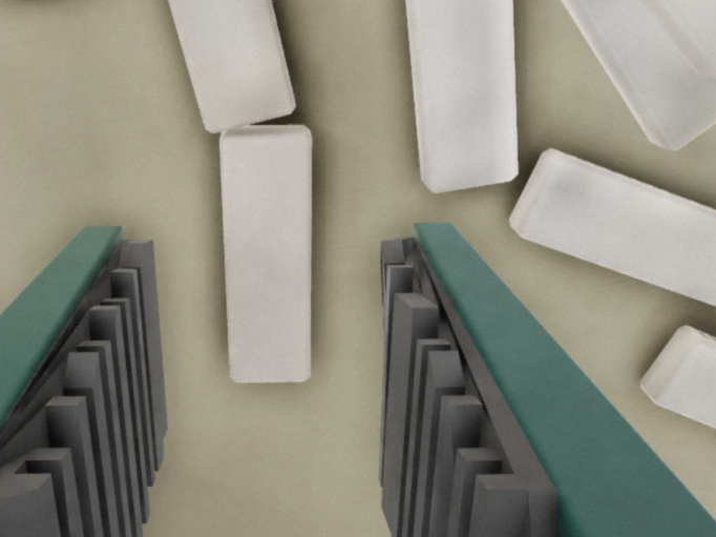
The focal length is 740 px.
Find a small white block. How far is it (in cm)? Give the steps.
Location: (265, 199)
Opposite edges: (265, 125), (265, 382)
Span in the image = 382 - 125 = 257 px
Physical span ≈ 3.2 cm
Distance from the camera = focal length · physical span / span in the image = 740 · 3.2 / 257 = 9.2 cm
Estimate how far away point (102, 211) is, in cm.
9.2
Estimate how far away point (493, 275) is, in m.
0.06
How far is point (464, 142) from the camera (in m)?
0.08
